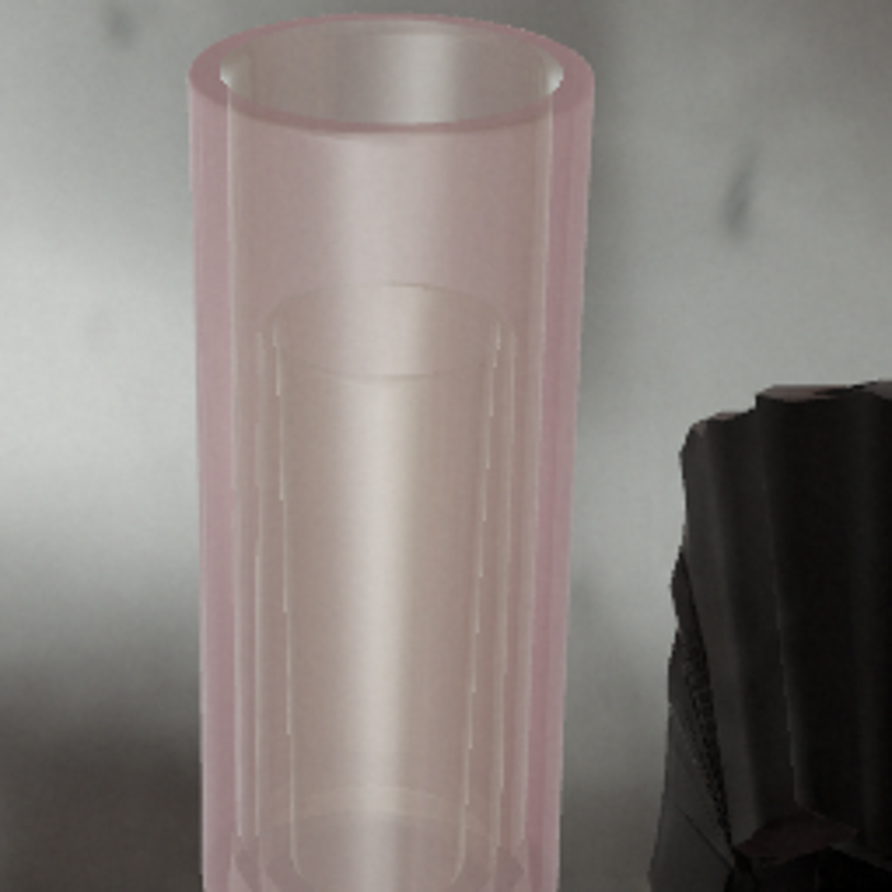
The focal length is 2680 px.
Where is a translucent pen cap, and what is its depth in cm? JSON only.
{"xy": [411, 536], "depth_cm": 9.9}
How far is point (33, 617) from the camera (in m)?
0.12
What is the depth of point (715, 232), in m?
0.11
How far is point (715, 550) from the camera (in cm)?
7.0
